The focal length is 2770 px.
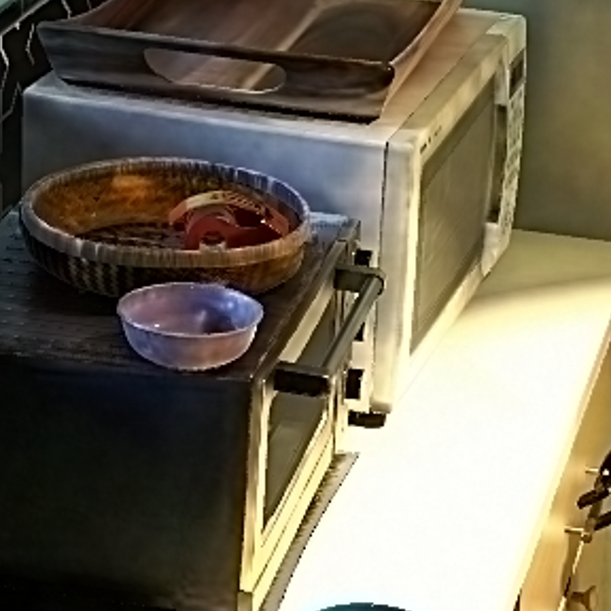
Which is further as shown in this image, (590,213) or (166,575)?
(590,213)

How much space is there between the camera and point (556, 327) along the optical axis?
3.046m

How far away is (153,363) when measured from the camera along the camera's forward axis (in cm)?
224.8

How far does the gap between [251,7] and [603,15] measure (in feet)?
1.448

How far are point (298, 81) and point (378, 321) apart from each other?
24.6 cm

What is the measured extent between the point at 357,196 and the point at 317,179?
0.043m

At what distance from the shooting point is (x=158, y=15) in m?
2.988

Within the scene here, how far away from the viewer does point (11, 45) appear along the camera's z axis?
294.3 centimetres

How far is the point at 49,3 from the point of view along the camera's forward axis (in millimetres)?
3055

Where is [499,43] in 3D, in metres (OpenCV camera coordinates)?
(0.210, -0.283, 3.004)

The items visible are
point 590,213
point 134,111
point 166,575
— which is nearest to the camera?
point 166,575

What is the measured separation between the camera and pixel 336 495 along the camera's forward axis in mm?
2619

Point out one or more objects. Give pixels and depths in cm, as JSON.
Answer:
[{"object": "brown wooden tray", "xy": [306, 64], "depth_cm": 267.2}]

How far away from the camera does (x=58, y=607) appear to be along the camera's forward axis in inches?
93.80

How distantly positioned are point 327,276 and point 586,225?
91.5cm

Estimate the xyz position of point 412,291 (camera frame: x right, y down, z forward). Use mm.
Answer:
(105, -14, 2729)

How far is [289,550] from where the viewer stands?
250.6 cm
